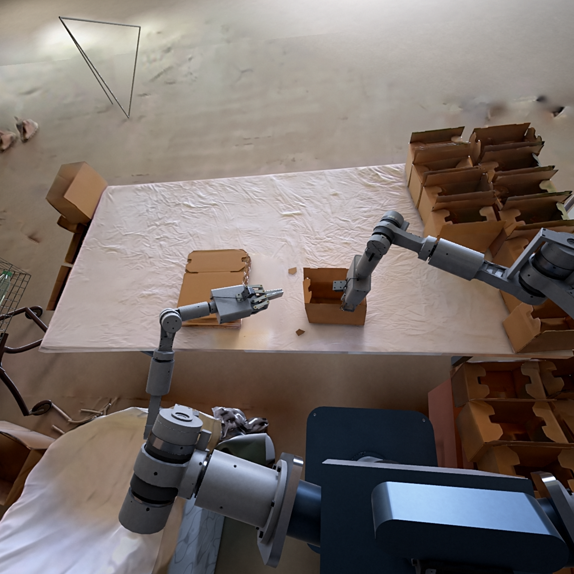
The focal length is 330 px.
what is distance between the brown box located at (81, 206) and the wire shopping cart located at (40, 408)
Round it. 1.2 meters
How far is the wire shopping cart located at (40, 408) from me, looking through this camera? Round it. About 1.9 meters.
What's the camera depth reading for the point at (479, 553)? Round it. It's about 0.3 meters away.
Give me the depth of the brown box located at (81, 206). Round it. The camera is 1.5 meters from the brown box located at (81, 206).
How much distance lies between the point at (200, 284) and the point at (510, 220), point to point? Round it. approx 1.1 meters
